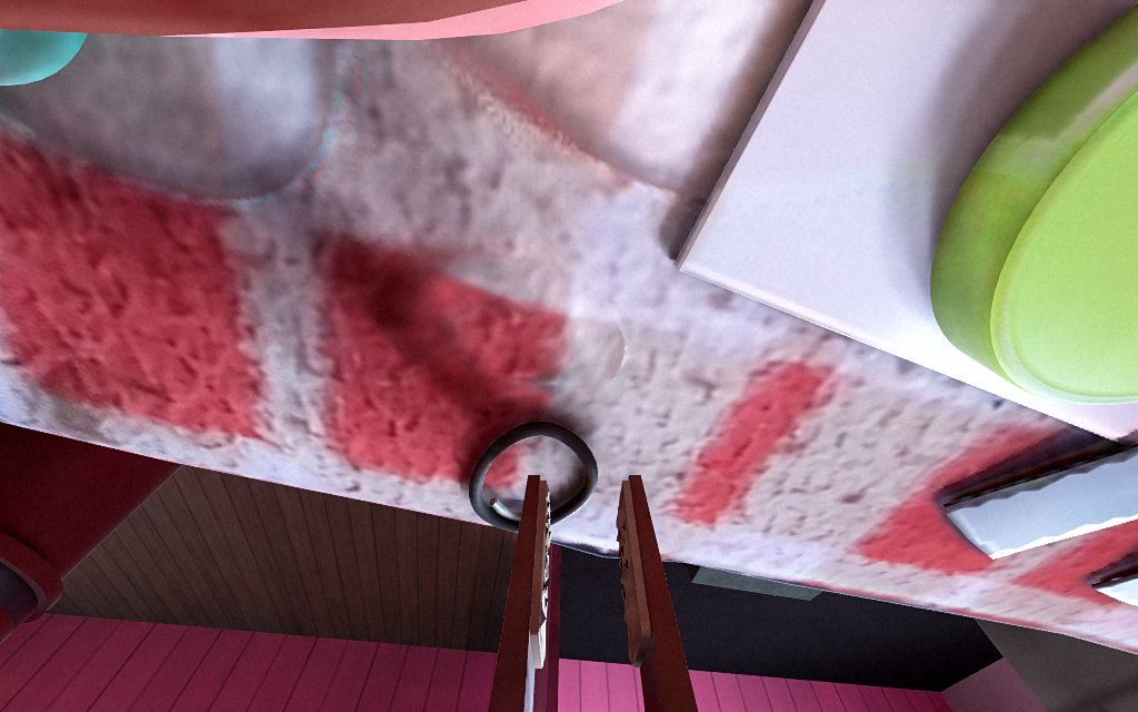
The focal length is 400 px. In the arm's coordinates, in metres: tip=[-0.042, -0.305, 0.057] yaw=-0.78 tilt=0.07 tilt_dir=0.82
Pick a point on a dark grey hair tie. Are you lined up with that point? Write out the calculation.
Dark grey hair tie: at (584, 495)
Going straight down, the gripper lands at: (582, 466)
Gap right in the image: about 0.001 m
Gap up in the image: about -0.008 m
Image right, in the arm's axes = (cos(yaw), sin(yaw)) = (cos(-0.78), sin(-0.78)) = (0.711, -0.703)
Image up, in the arm's axes = (-sin(yaw), cos(yaw)) = (0.703, 0.711)
Move = gap right * image right + gap up * image up = 0.001 * (0.711, -0.703) + (-0.008) * (0.703, 0.711) = (-0.005, -0.006) m
New position = tip + move = (-0.042, -0.305) + (-0.005, -0.006) = (-0.047, -0.311) m
Distance to move = sqrt((-0.005)^2 + (-0.006)^2) = 0.008 m
Lined up (within 0.02 m)? 0.008 < 0.02, so yes
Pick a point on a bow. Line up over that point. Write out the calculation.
Bow: at (1071, 513)
Going straight down, the gripper lands at: (582, 466)
Gap right in the image: about 0.169 m
Gap up in the image: about -0.017 m
Image right, in the arm's axes = (cos(yaw), sin(yaw)) = (cos(-0.78), sin(-0.78)) = (0.711, -0.703)
Image up, in the arm's axes = (-sin(yaw), cos(yaw)) = (0.703, 0.711)
Move = gap right * image right + gap up * image up = 0.169 * (0.711, -0.703) + (-0.017) * (0.703, 0.711) = (0.108, -0.131) m
New position = tip + move = (-0.042, -0.305) + (0.108, -0.131) = (0.066, -0.436) m
Distance to move = sqrt(0.108^2 + (-0.131)^2) = 0.170 m
Lined up before moving (within 0.02 m)? 0.170 >= 0.02, so no
